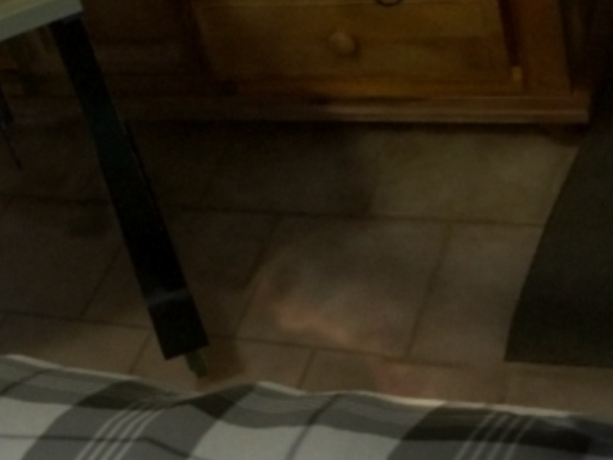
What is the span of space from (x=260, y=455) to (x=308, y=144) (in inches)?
58.98

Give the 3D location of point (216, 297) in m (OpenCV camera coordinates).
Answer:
(-0.151, 0.112, 2.409)

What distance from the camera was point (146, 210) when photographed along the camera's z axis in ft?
7.529

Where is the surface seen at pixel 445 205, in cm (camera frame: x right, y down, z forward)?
(23.0, -4.1, 244.9)

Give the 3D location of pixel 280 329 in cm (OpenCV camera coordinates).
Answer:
(-4.3, 16.0, 232.1)

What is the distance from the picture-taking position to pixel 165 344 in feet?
7.140

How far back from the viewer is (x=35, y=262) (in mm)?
2579

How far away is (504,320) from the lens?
223.4 cm

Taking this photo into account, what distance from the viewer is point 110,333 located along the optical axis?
2.401m

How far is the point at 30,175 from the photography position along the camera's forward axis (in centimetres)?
277.4

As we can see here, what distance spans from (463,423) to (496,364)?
3.179ft

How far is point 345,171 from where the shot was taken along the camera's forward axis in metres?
2.572

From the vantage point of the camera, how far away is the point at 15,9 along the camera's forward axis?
5.663ft

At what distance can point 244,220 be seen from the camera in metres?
2.536

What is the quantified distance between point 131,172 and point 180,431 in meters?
1.066

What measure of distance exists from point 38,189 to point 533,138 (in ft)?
3.050
